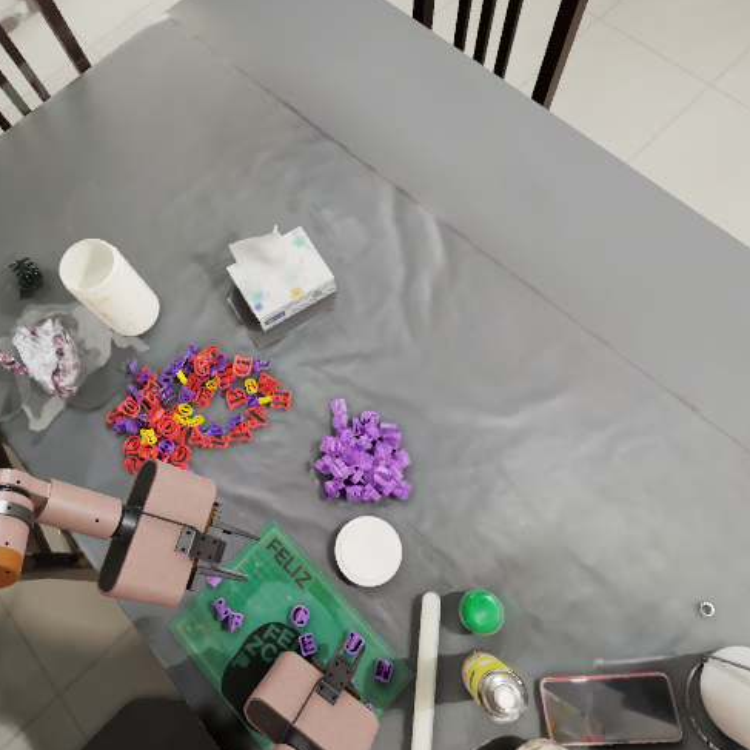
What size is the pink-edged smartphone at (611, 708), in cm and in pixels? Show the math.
True span ≈ 17.2 cm
Edges: (543, 712), (675, 706)
Apparent span = √((675 − 543)² + (712 − 706)²) = 132 px
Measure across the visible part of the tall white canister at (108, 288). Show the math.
True span ≈ 9.5 cm
Edges: (89, 308), (131, 266)
Apparent span = √((131 − 89)² + (308 − 266)²) = 59 px
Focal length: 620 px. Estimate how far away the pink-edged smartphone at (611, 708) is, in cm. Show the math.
Distance from the camera = focal length × true span ÷ apparent span = 620 × 17.2 ÷ 132 = 80.8 cm
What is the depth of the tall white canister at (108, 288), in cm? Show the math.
Distance from the camera = focal length × true span ÷ apparent span = 620 × 9.5 ÷ 59 = 99.8 cm
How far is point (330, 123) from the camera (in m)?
1.252
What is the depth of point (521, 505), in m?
0.954
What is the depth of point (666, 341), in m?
1.018
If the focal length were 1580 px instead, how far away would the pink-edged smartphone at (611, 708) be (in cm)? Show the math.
Distance from the camera = focal length × true span ÷ apparent span = 1580 × 17.2 ÷ 132 = 205.9 cm
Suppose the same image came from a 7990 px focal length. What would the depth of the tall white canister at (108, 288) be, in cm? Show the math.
Distance from the camera = focal length × true span ÷ apparent span = 7990 × 9.5 ÷ 59 = 1286.5 cm
